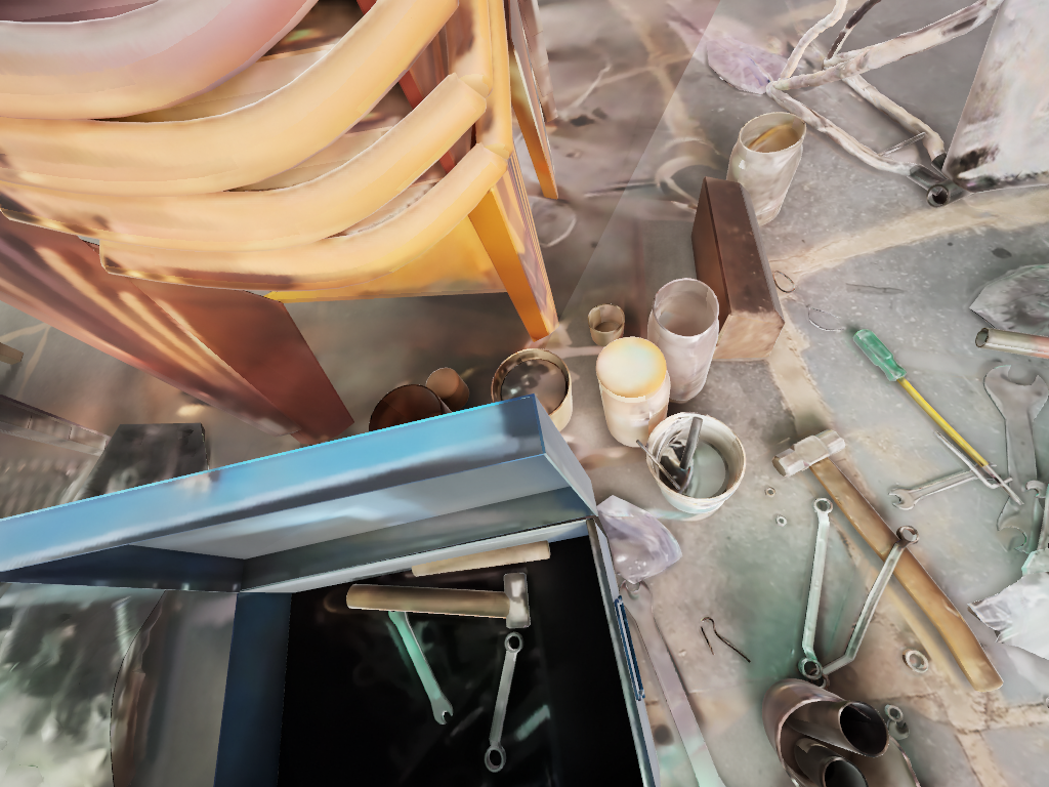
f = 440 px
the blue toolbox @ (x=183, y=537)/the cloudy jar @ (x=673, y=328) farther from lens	The cloudy jar.
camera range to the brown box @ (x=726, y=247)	65.2cm.
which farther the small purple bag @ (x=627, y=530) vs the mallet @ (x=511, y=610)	The small purple bag.
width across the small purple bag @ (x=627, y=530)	7.9cm.
